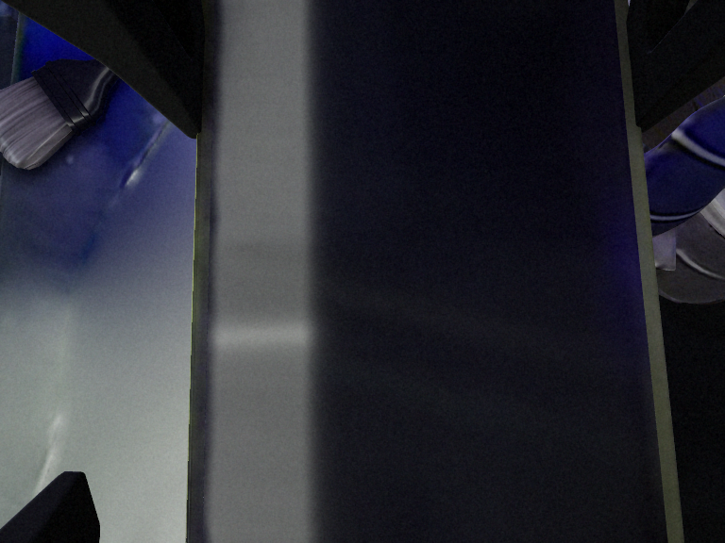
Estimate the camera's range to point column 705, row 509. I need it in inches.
30.4 inches
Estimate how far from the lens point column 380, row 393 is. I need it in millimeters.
133 millimeters
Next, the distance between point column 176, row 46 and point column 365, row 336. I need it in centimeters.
5.6 centimeters
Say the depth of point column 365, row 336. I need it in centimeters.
13.5 centimeters
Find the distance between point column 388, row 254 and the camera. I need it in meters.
0.139 meters
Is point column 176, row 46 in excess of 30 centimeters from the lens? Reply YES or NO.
NO
